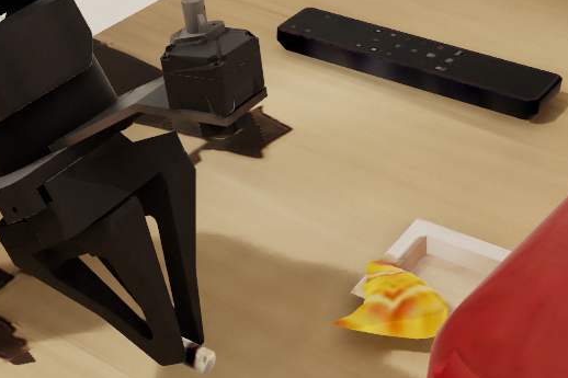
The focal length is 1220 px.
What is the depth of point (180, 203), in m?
0.476
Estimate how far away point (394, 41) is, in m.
0.801
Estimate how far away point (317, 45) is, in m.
0.807
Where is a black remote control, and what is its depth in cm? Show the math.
Position in the image: (319, 27)
Edge pixels: (278, 25), (551, 99)
Size in the image = sqrt((551 - 278)^2 + (99 - 25)^2) = 283 px
Actual size: about 18.9 cm
Depth = focal length * actual size / size in the image = 1220 * 18.9 / 283 = 81.5 cm
